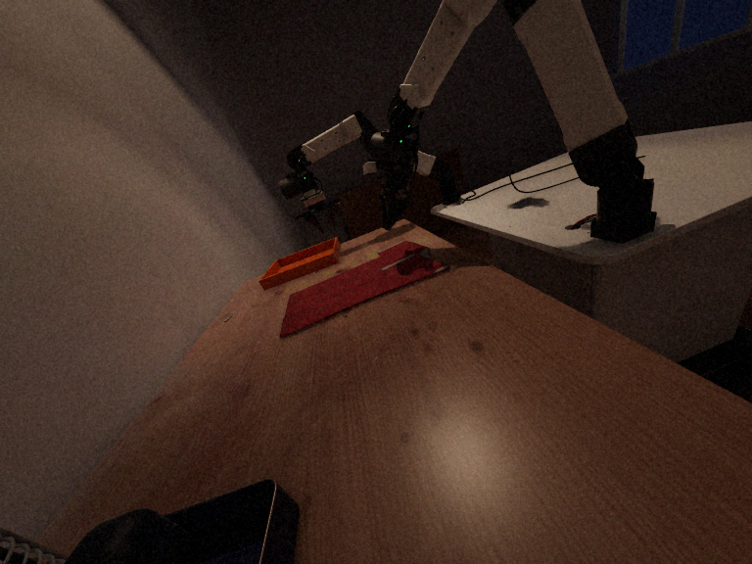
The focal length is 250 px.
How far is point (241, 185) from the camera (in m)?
1.594
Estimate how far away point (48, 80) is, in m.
0.590
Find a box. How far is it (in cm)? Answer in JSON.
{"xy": [324, 251], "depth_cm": 102.9}
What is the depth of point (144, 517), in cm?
20.0
